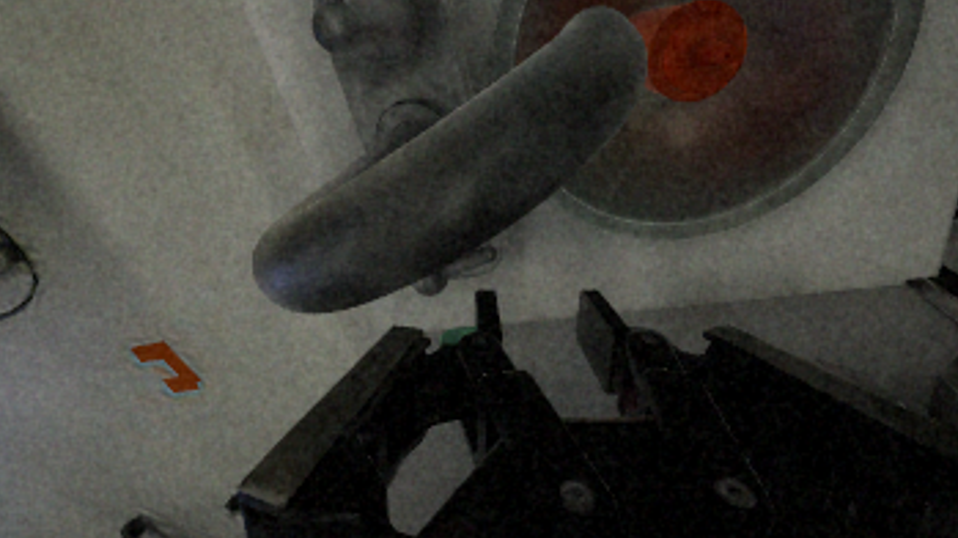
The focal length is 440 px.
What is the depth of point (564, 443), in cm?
8.0
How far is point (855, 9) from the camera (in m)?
0.181
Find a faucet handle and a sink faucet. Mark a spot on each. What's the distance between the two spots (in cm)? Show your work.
Faucet handle: at (344, 31), depth ≈ 14.3 cm
Sink faucet: at (391, 204), depth ≈ 6.1 cm
Difference across the image ≈ 7.4 cm
Depth difference = 14.3 - 6.1 = 8.2 cm
Straight-line distance = √(difference across the image² + depth difference²) = √(7.4² + 8.2²) = 11.0 cm
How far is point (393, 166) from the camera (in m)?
0.062
